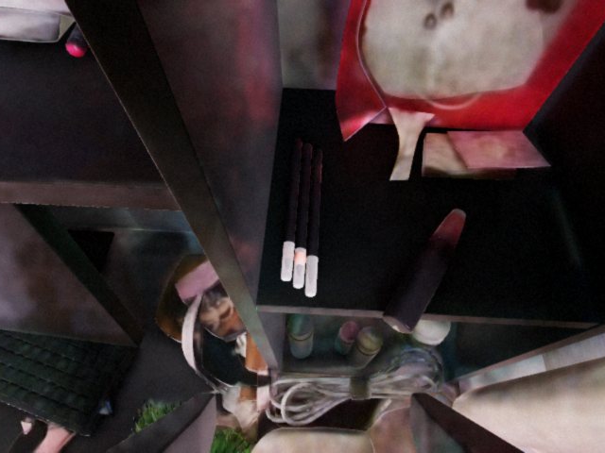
| depth to the point at column 41, row 30 | 6.6 in |
| depth to the pink card @ column 478, row 148 | 12.8 in |
| depth to the red panel @ column 354, row 95 | 11.4 in |
| depth to the pink-capped bottle @ column 341, row 342 | 20.2 in |
| depth to the white power cord @ column 353, row 386 | 19.5 in |
| depth to the red-tipped tube @ column 416, row 286 | 9.9 in |
| spatial distance the red panel @ column 354, row 95 to the red-tipped tube @ column 416, row 286 | 6.1 in |
